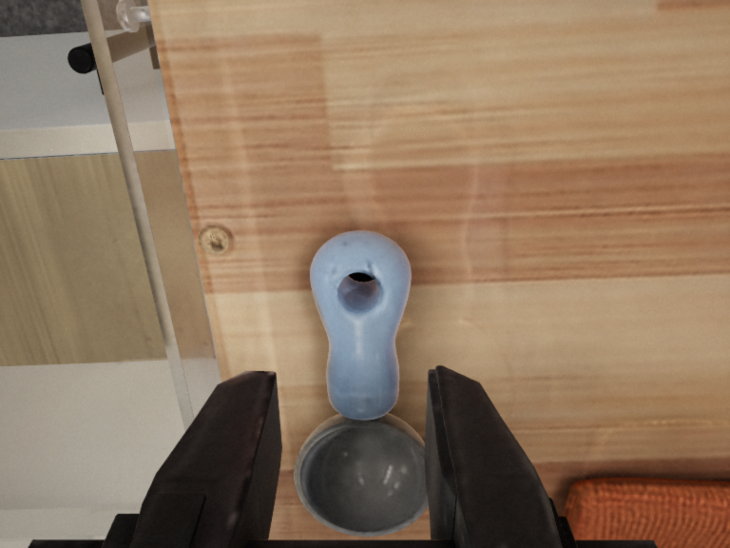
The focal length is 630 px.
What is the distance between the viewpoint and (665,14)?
5.05 inches

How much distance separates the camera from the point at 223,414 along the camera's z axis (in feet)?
0.390

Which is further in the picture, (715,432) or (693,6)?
(715,432)

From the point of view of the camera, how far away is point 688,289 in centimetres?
15.7

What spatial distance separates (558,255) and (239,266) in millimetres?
78

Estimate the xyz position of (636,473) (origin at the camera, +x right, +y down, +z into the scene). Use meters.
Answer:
(0.079, 0.058, 0.184)

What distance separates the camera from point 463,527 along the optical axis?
0.094 m

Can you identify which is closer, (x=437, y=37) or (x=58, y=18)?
(x=437, y=37)

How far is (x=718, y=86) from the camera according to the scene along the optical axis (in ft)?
0.441

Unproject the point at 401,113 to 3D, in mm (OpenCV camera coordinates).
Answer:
(8, -35, 139)

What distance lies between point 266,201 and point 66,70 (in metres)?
0.331

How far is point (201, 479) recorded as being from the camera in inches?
4.06

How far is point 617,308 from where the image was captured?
0.523 feet

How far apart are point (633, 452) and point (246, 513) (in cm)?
12.5

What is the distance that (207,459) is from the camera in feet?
0.354

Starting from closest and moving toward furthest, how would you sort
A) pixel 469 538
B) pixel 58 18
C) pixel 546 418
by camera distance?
pixel 469 538, pixel 546 418, pixel 58 18

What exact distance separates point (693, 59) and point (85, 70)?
260mm
